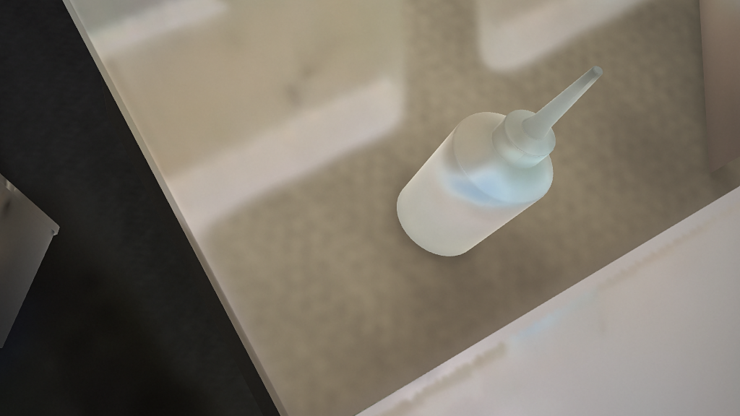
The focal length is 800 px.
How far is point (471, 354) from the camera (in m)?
0.346
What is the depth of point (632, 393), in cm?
35.5
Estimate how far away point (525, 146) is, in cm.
40.2
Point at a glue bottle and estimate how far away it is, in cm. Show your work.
Pixel: (478, 182)
Opposite edges: (433, 153), (507, 222)
Span in the image = sqrt((507 - 433)^2 + (222 - 153)^2) = 101 px
Actual span: about 5.9 cm
Depth = focal length * actual span / span in the image = 800 * 5.9 / 101 = 46.7 cm
